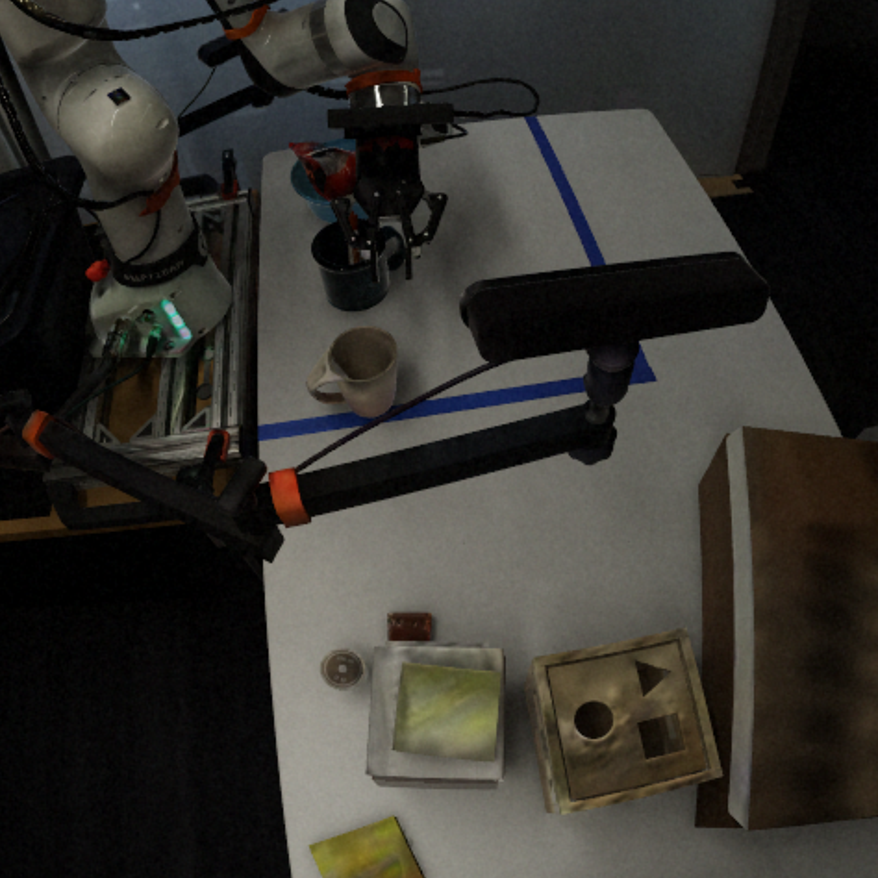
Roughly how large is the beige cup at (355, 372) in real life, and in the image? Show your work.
True span ≈ 9.9 cm
Edge pixels: (345, 403), (372, 326)
Apparent span = √((372 - 345)² + (403 - 326)²) = 82 px
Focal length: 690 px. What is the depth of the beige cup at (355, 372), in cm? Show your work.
Distance = focal length · true span / apparent span = 690 · 9.9 / 82 = 83.3 cm
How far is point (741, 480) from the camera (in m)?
0.64
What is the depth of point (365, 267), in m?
0.91
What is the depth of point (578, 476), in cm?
80.9
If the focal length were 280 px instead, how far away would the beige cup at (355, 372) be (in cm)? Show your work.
Distance = focal length · true span / apparent span = 280 · 9.9 / 82 = 33.8 cm
